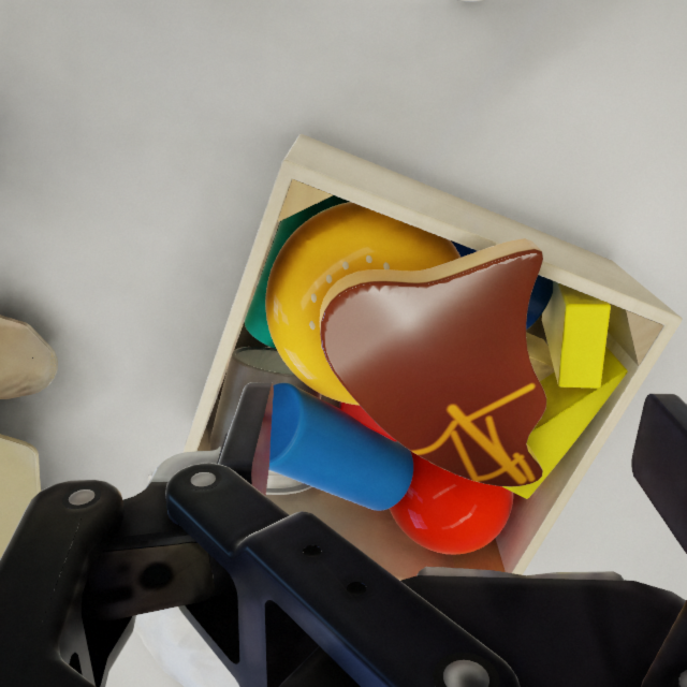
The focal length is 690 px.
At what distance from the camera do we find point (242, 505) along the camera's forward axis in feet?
0.350

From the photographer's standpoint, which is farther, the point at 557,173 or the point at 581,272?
the point at 557,173

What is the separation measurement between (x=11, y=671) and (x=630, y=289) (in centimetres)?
20.0

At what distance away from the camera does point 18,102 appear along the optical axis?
245mm

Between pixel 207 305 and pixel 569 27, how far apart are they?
166 mm

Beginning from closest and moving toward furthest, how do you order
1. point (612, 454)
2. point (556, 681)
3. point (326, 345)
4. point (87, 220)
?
point (556, 681), point (326, 345), point (87, 220), point (612, 454)

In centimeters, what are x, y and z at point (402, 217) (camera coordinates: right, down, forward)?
(1.7, -3.6, 19.8)

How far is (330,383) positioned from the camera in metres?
0.220

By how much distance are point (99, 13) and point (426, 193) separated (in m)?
0.127

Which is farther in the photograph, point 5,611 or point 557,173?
point 557,173

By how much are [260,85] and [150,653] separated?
0.279 meters

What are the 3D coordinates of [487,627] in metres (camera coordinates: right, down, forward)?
(0.019, 0.037, 0.088)

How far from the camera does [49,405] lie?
294mm

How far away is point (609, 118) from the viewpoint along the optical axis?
0.808 ft

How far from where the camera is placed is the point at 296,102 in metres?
0.245

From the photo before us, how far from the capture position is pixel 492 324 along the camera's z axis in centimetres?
19.9

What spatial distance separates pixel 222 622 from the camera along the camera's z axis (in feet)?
0.374
